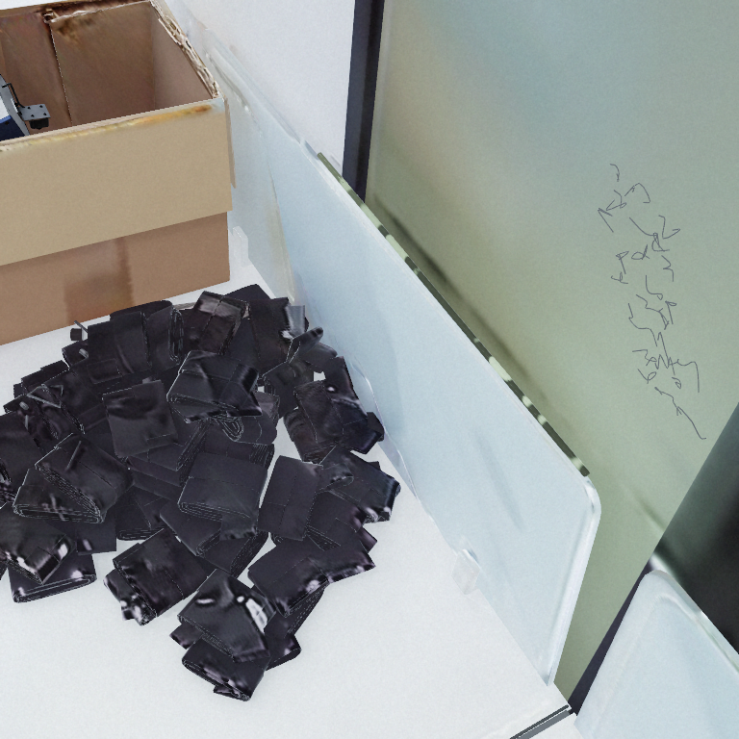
How far is it from the surface at (35, 289) over to the surface at (31, 130)?
(A) 0.31 m (B) 0.21 m
Answer:
(A)
0.9 m: is the surface at (321, 300) farther than that from the camera?
(A) Yes (B) No
Answer:
(A)
The surface at (35, 289) farther than the surface at (227, 670) by?
(A) 1.23 m (B) 0.58 m (C) 0.27 m
Answer:
(C)
Give the depth of the surface at (198, 223) relative to the camera.
(A) 1.32 m (B) 0.92 m (C) 2.74 m (D) 1.90 m
Answer:
(A)
Give the 3D distance separating the surface at (321, 300) and the surface at (246, 298).
(A) 0.54 m (B) 1.08 m (C) 0.27 m (D) 0.14 m
Answer:
(D)
closer to camera: the surface at (31, 130) or the surface at (64, 396)?
(A) the surface at (64, 396) (B) the surface at (31, 130)
Answer:
(A)
